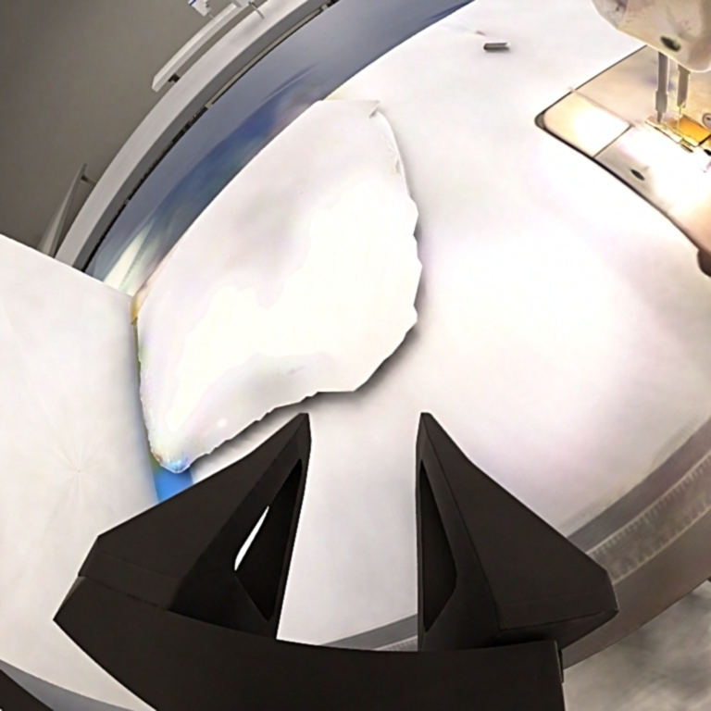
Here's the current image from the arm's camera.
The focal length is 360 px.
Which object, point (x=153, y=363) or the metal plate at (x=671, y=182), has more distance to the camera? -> Point (x=153, y=363) lies farther out.
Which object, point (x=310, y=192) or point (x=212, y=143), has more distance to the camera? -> Point (x=212, y=143) lies farther out.
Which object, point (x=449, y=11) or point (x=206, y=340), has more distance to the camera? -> Point (x=449, y=11) lies farther out.
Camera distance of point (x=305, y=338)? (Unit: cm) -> Roughly 23.7 cm.
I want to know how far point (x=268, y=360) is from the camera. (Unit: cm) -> About 24.9 cm.
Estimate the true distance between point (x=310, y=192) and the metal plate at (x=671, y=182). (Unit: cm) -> Approximately 27.2 cm.
